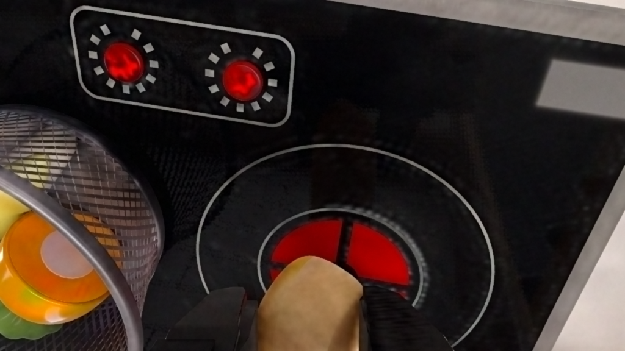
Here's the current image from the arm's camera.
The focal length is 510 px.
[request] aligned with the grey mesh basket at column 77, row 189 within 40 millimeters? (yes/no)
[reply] No.
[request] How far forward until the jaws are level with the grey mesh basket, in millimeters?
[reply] 50
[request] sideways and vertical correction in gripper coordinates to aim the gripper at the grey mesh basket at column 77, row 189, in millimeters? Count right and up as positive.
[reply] (-82, 29)
